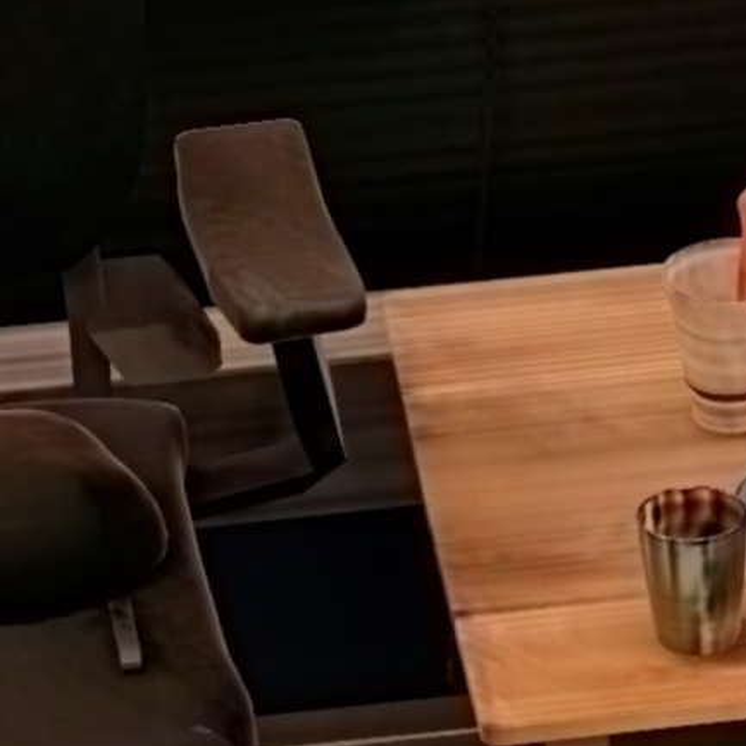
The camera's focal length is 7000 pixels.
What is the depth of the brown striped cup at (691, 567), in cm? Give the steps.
Actual size ≈ 10.8 cm
Opposite edges: (691, 485), (691, 656)
Size in pixels = 656 − 485 = 171 px
Depth = focal length × actual size ÷ size in pixels = 7000 × 10.8 ÷ 171 = 442.1 cm
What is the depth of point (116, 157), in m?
4.724
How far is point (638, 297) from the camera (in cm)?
483.3
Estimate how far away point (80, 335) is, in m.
4.791
